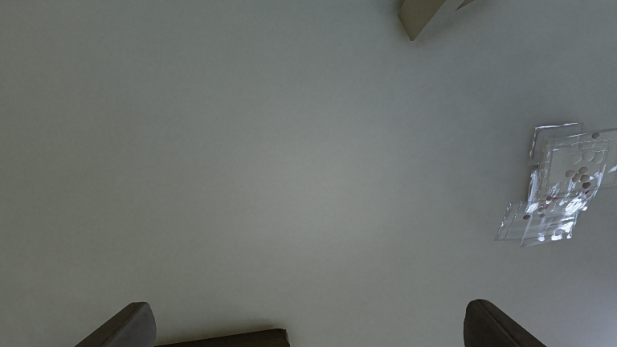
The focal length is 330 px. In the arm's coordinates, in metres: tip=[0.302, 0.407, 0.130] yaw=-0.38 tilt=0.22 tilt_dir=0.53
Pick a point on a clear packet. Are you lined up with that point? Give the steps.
Clear packet: pixel (583, 158)
Going straight down, the gripper lands at: (280, 164)
Error right in the image: about 0.211 m
Error up in the image: about 0.006 m
Image right, in the arm's axes = (cos(yaw), sin(yaw)) = (cos(-0.38), sin(-0.38)) = (0.929, -0.371)
Image up, in the arm's axes = (-sin(yaw), cos(yaw)) = (0.371, 0.929)
Move = error right * image right + error up * image up = 0.211 * (0.929, -0.371) + 0.006 * (0.371, 0.929) = (0.198, -0.073) m
New position = tip + move = (0.302, 0.407) + (0.198, -0.073) = (0.500, 0.334) m
Length of the move = sqrt(0.198^2 + (-0.073)^2) = 0.211 m
Lined up (within 0.02 m)? 0.211 >= 0.02, so no
